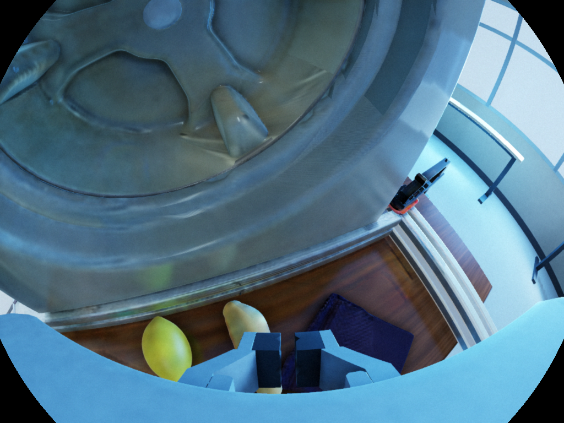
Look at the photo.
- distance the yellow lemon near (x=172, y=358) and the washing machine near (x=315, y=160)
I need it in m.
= 0.173
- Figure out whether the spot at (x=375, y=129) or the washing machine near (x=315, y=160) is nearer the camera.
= spot at (x=375, y=129)
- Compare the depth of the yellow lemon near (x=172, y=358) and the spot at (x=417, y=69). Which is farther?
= yellow lemon near (x=172, y=358)
